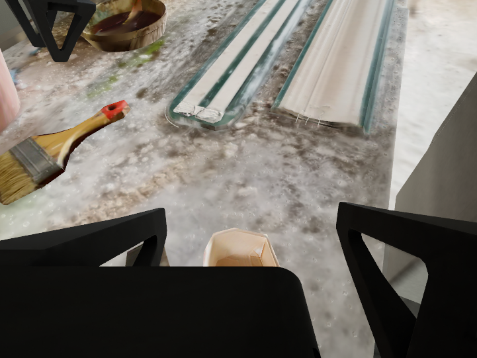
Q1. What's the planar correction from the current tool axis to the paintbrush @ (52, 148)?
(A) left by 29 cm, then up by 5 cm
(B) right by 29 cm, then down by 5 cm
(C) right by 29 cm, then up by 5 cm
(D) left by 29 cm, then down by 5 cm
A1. D

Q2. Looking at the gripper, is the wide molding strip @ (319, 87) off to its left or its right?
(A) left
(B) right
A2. B

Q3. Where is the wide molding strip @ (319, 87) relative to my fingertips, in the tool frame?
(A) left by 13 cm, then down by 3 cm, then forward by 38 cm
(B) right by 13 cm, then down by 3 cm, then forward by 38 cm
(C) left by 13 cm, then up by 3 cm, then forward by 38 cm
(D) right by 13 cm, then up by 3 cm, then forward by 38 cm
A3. D

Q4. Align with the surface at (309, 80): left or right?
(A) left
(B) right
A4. B

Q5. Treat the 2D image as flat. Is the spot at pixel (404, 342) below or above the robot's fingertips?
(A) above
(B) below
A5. B

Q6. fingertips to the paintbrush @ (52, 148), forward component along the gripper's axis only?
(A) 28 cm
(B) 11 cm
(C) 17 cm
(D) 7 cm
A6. A

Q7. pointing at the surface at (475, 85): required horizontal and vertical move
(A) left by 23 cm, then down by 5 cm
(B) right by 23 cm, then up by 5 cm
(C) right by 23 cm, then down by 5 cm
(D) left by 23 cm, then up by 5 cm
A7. B

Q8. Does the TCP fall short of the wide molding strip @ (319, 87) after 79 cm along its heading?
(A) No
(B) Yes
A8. A

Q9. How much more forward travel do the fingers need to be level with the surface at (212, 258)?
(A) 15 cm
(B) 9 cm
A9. B

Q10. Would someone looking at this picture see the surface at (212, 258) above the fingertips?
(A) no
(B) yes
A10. A

